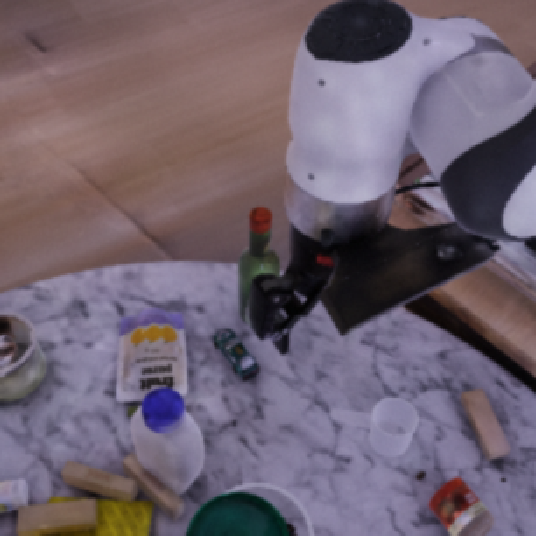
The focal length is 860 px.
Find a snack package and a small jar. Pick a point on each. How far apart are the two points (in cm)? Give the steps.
Snack package: pixel (142, 361), depth ~ 95.3 cm
Small jar: pixel (472, 510), depth ~ 82.9 cm
Difference in the image plane ~ 36.0 cm
Depth difference = 95.3 - 82.9 = 12.4 cm
Straight-line distance = sqrt(difference in the image plane**2 + depth difference**2) = sqrt(36.0**2 + 12.4**2) = 38.1 cm
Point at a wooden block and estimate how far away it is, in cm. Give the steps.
Location: (486, 433)
Edges: (469, 390), (500, 457)
Span in the image = sqrt((500 - 469)**2 + (457 - 390)**2) = 74 px
True span ~ 7.8 cm
Depth = focal length * true span / span in the image = 860 * 7.8 / 74 = 90.6 cm
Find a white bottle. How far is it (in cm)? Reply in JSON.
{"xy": [170, 452], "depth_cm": 80.1}
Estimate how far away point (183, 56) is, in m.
2.541
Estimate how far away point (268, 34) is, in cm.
263.1
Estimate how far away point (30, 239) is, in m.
2.053
